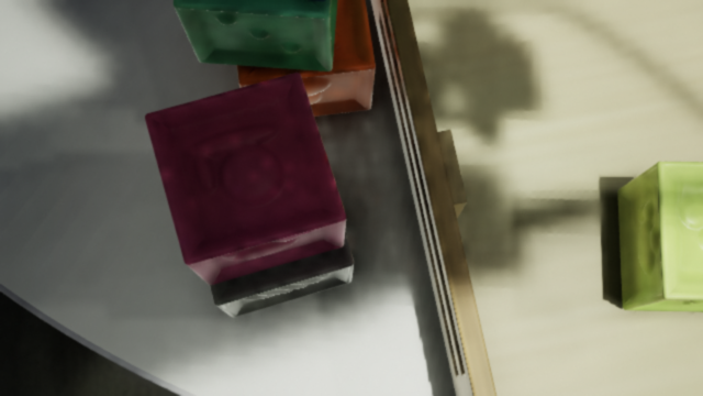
Verify: the spot at (665, 116) has smaller depth from the camera than the spot at (312, 37). No
When you look at this photo, can you tell me which of the two, the spot at (218, 288) or the pink block seen at (266, 195), is positioned farther away from the camera that took it? The spot at (218, 288)
What's the z-distance of the spot at (82, 374) from the camera? Roughly 110.1cm
From the camera, how far is the spot at (138, 228)? Roughly 39.4cm
the depth at the spot at (35, 321)? Roughly 111.5cm
What's the camera depth reading for the spot at (81, 28)? Roughly 41.4cm
distance from the pink block seen at (266, 195) to the spot at (82, 374)? Roughly 89.3cm
